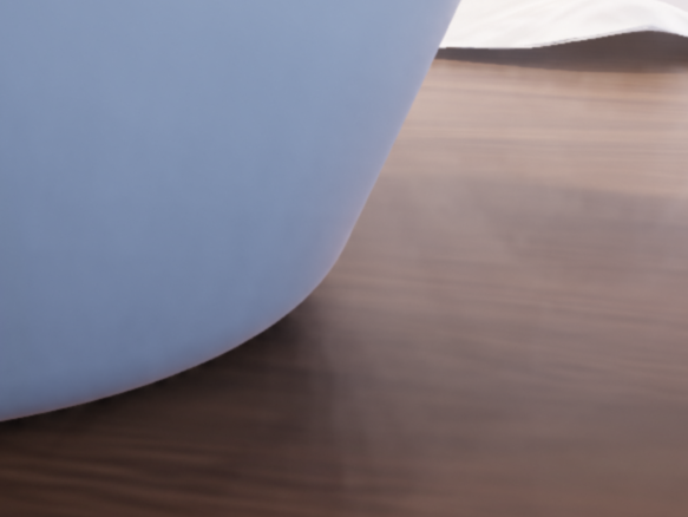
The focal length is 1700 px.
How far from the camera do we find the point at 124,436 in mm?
177

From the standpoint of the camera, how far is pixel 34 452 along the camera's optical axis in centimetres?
17.3

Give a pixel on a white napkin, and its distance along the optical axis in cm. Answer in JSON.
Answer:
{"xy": [505, 2], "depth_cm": 40.8}

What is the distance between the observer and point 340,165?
0.183 meters

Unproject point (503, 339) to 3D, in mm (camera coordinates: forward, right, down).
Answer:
(207, 19, 10)

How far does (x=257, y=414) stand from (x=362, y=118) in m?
0.033

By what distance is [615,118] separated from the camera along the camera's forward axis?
32.6 centimetres

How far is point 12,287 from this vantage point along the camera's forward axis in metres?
0.159

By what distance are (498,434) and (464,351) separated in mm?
26

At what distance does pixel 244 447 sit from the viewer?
6.86 inches

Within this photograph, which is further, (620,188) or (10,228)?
(620,188)

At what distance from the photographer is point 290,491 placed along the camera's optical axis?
0.164 meters

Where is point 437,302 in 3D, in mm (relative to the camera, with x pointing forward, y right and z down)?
(220, 12, 6)

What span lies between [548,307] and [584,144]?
0.092m

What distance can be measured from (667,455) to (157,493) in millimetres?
52

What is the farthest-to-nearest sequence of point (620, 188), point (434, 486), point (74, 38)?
point (620, 188), point (434, 486), point (74, 38)

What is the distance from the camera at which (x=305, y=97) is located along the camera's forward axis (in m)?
0.168

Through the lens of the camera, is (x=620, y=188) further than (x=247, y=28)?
Yes
